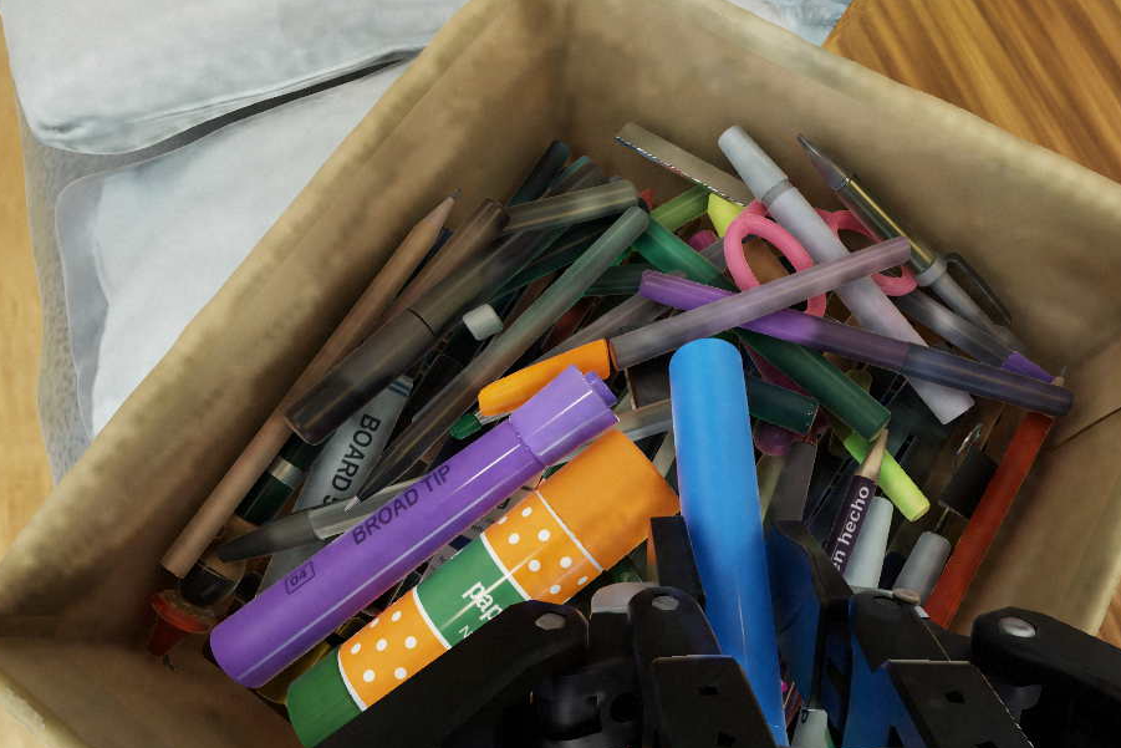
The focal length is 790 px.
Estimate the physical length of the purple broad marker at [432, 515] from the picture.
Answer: Roughly 92 millimeters.
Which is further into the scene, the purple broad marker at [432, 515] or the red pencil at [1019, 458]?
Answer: The red pencil.
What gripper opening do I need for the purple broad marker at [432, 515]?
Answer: Roughly 18 millimeters.
